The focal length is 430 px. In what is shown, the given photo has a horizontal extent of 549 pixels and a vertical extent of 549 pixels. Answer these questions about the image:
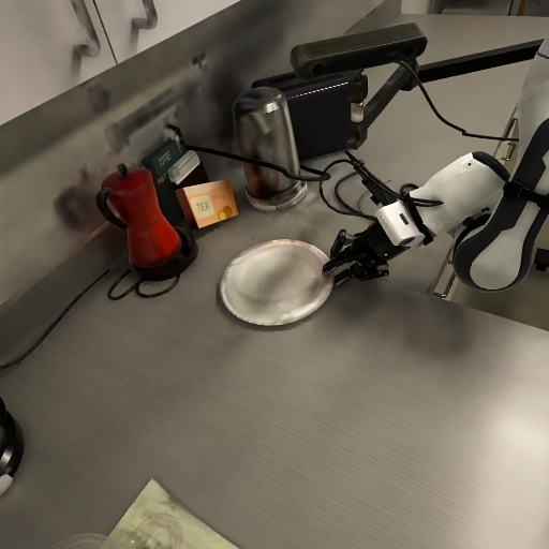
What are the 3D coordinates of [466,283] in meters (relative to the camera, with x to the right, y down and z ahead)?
(0.289, 0.014, 0.639)

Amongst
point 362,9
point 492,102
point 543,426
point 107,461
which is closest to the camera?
point 543,426

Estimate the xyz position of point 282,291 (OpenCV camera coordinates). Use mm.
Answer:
(16, 34, 859)

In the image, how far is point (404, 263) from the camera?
2.869ft

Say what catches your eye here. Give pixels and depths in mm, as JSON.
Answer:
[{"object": "white plate", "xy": [275, 280], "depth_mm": 883}, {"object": "red coffee pot", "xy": [136, 202], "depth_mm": 803}]

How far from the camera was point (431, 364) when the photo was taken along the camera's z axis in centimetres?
70.5

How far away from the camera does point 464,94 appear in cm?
136.3

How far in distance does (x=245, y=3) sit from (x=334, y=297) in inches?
32.76

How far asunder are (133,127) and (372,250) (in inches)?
22.98

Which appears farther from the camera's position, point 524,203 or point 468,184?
point 468,184

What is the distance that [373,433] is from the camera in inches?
25.04

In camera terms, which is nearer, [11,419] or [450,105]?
[11,419]

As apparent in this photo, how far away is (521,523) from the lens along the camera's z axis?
0.533 meters

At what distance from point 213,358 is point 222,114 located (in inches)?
28.32

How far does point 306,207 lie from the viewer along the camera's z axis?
1.049m

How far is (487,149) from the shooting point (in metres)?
1.129

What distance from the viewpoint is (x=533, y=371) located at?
67.4cm

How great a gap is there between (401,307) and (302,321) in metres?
0.186
